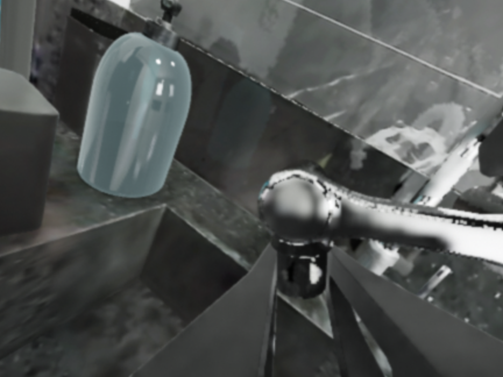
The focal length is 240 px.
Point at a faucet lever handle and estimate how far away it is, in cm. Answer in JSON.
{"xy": [425, 292], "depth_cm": 22.0}
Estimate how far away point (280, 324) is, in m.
0.224
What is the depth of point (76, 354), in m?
0.203
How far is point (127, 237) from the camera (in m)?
0.228
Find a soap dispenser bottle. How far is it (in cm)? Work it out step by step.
Location: (150, 116)
Edge pixels: (120, 196), (152, 39)
Size in pixels = sqrt((152 - 120)**2 + (196 - 39)**2) = 160 px
Physical size ~ 13.7 cm
Distance from the camera = focal length * physical size / size in pixels = 240 * 13.7 / 160 = 20.6 cm
